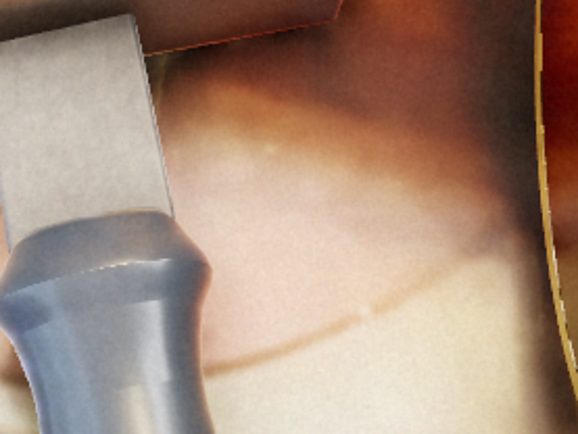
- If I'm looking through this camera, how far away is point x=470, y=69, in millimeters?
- I'd say 162 mm.
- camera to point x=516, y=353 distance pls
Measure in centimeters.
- Roughly 14.7 cm.
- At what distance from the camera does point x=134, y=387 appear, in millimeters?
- The camera is 117 mm from point x=134, y=387.
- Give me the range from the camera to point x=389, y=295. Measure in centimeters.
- Estimated at 14.8 cm.
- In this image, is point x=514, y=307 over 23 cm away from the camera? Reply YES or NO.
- NO.
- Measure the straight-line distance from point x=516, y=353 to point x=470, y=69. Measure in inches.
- It comes to 1.8 in.
